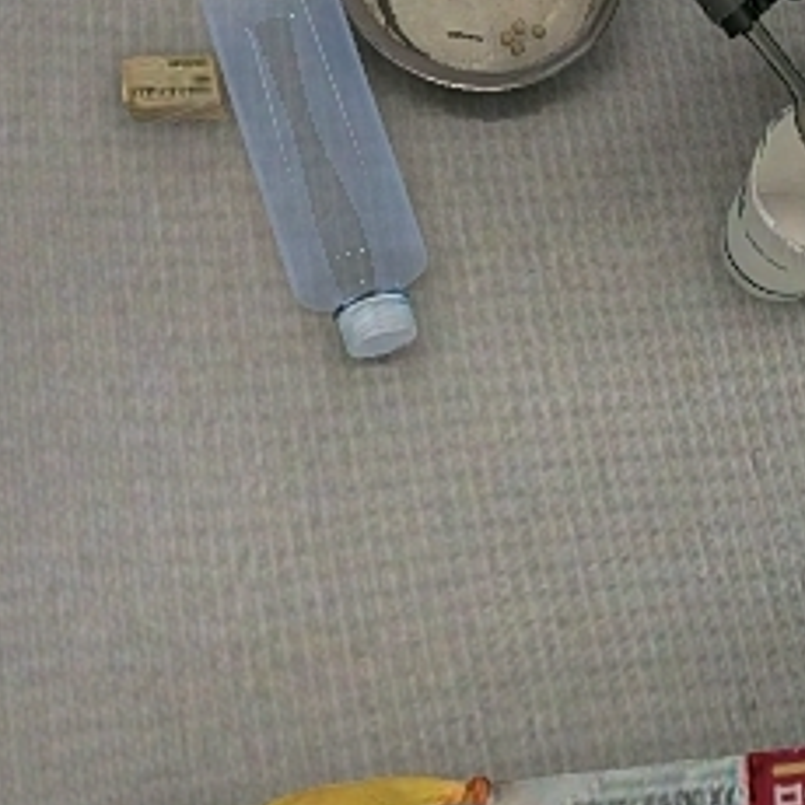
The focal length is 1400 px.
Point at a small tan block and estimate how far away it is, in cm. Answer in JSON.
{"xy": [194, 92], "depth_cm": 61.7}
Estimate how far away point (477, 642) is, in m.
0.583
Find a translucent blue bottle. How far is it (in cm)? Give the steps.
Position in the image: (292, 75)
Endpoints: (249, 151), (377, 108)
Span in pixels = sqrt((377 - 249)^2 + (151 - 108)^2) = 135 px
Physical span ≈ 5.7 cm
Distance from the camera = focal length * physical span / span in pixels = 1400 * 5.7 / 135 = 59.1 cm
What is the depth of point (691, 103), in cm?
66.9
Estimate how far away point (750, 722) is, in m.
0.590
